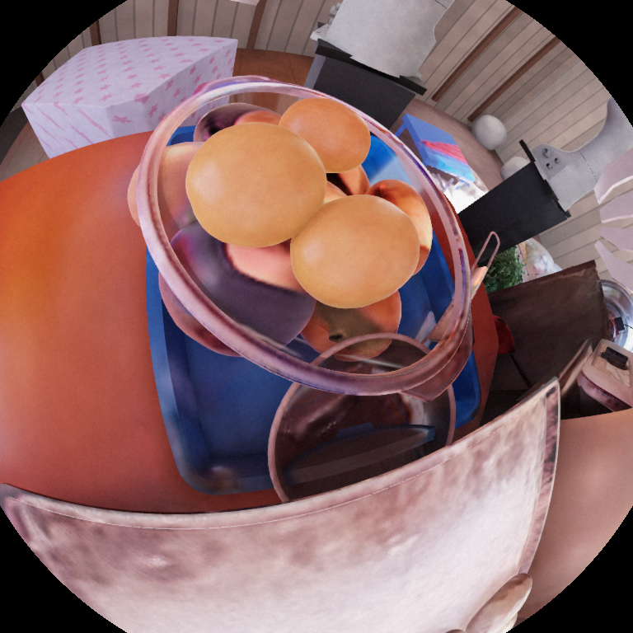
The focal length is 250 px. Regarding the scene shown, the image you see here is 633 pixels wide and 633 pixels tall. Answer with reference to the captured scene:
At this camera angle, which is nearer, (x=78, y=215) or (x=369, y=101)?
(x=78, y=215)

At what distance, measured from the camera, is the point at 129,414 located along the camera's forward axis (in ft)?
0.503

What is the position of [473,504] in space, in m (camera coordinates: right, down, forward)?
(0.090, 0.108, 0.097)

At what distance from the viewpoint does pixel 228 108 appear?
15.9 cm

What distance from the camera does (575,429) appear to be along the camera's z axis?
129 millimetres

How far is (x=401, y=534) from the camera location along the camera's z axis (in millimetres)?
82

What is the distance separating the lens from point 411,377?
0.133 m

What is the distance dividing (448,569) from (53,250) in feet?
1.350

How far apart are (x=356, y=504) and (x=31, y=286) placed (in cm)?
31.8

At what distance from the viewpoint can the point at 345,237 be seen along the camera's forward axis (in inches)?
4.56

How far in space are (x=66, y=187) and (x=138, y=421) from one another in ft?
0.886

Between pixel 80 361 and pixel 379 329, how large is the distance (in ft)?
0.803

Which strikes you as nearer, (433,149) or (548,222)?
(548,222)

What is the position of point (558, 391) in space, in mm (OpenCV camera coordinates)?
(194, 60, 131)

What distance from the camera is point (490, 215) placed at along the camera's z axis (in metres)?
0.599

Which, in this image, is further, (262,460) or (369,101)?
(369,101)

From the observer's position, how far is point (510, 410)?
0.344 feet
